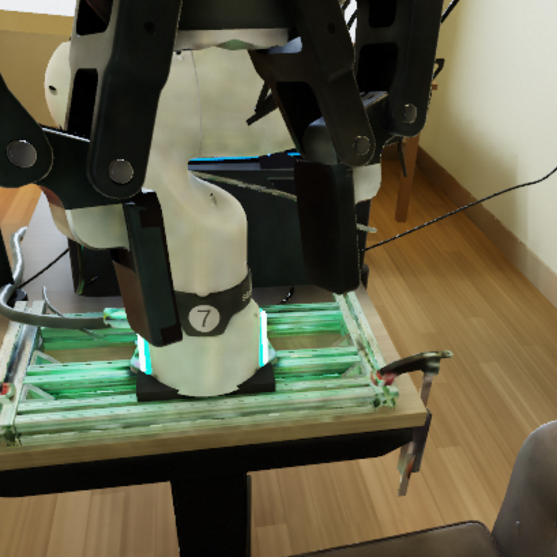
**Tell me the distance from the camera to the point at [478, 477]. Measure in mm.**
1672 mm

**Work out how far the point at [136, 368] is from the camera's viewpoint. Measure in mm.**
791 mm

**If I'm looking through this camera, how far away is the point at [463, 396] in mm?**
2019 mm

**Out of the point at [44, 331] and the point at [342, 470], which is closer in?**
the point at [44, 331]

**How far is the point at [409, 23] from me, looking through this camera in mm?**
174 mm

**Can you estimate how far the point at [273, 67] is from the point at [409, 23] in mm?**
40 mm

